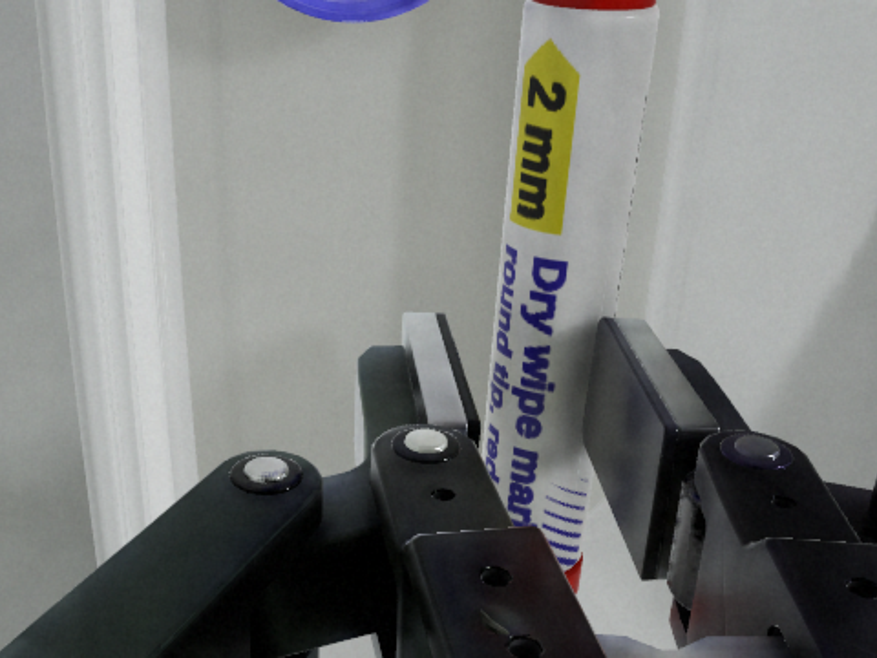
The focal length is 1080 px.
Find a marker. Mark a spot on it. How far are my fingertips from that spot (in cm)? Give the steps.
Where the fingertips would meet: at (514, 370), depth ~ 16.6 cm
Marker: at (567, 196), depth ~ 15.2 cm
Ahead = object depth - fingertip depth = 15.2 - 16.6 = -1.4 cm
Right of the fingertips ~ 0.5 cm
Down from the fingertips ~ -2.5 cm
Total distance = sqrt(ahead**2 + right**2 + down**2) = sqrt((-1.4)**2 + 0.5**2 + (-2.5)**2) = 2.9 cm
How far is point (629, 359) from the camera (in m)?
0.145
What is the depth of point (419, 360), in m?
0.143
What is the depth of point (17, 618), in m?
0.181
